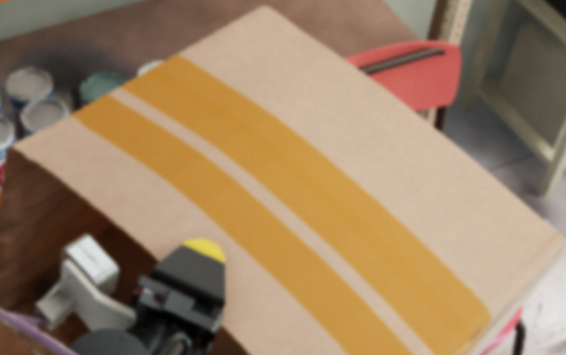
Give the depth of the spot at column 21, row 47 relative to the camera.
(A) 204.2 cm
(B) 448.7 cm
(A)

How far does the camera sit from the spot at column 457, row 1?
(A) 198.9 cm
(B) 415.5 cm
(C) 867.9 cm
(A)

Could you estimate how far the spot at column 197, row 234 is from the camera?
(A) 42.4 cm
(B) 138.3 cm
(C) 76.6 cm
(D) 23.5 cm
(C)

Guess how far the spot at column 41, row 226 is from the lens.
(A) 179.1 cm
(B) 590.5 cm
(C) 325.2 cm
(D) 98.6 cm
(D)

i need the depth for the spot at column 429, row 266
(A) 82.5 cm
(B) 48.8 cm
(A)

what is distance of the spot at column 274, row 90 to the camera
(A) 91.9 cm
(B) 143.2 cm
(A)

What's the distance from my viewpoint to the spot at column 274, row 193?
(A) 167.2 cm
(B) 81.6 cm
(B)

